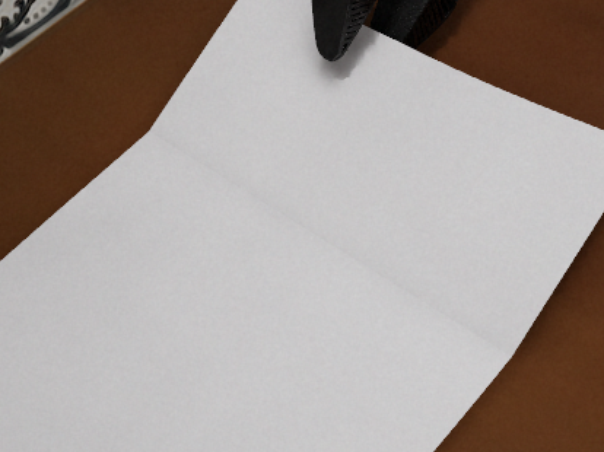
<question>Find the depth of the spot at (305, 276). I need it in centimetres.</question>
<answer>43 centimetres</answer>
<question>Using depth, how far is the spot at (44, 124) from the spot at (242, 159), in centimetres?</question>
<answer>11 centimetres</answer>
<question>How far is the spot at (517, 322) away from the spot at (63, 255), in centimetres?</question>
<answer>20 centimetres</answer>
